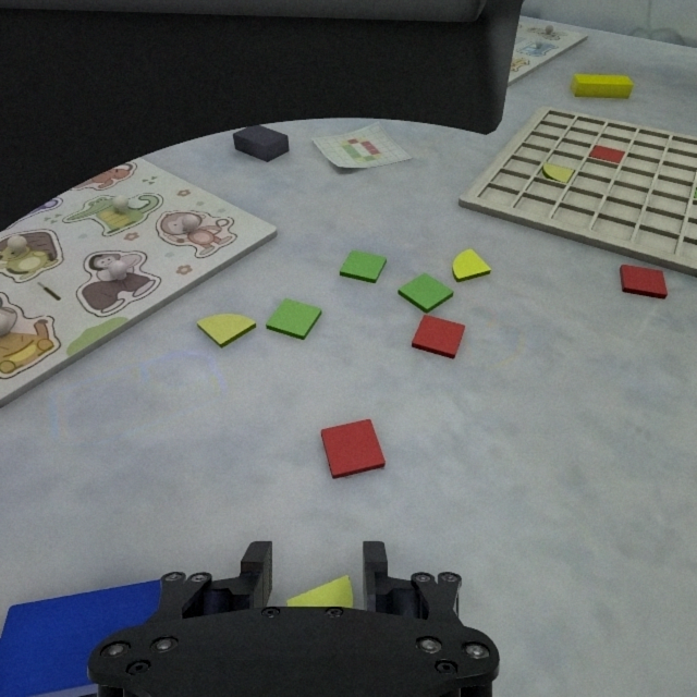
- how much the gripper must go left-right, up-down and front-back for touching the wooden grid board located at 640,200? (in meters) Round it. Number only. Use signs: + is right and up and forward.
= [0.24, 0.20, 0.20]
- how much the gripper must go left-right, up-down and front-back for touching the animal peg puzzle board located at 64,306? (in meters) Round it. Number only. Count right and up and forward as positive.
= [-0.16, 0.11, 0.12]
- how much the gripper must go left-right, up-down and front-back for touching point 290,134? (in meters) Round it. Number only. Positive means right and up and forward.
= [-0.05, 0.30, 0.29]
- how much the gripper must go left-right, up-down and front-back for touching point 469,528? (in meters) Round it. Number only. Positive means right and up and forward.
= [0.06, 0.00, 0.03]
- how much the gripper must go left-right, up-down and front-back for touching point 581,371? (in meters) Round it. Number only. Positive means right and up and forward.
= [0.14, 0.07, 0.09]
